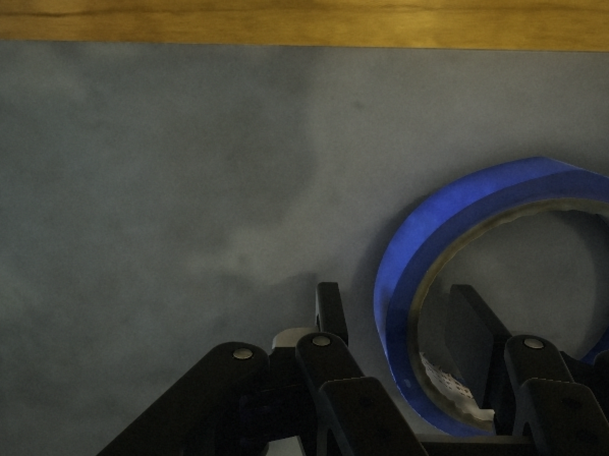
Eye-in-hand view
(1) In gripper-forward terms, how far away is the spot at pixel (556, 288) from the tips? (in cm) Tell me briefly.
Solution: Around 1.2cm to go.
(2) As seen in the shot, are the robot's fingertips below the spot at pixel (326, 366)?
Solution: No.
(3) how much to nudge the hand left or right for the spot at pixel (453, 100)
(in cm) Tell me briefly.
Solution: Estimate: 1.7cm to the right.
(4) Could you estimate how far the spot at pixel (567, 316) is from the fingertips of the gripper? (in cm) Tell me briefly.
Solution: About 6.6cm from the spot at pixel (567, 316).
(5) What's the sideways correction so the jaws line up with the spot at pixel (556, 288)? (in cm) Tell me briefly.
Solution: About 5.9cm to the right.
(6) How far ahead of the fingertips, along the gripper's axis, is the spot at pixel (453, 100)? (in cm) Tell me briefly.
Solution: The spot at pixel (453, 100): 1.2cm.
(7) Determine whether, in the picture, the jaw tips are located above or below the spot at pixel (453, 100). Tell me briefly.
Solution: In the picture, the jaw tips are below the spot at pixel (453, 100).
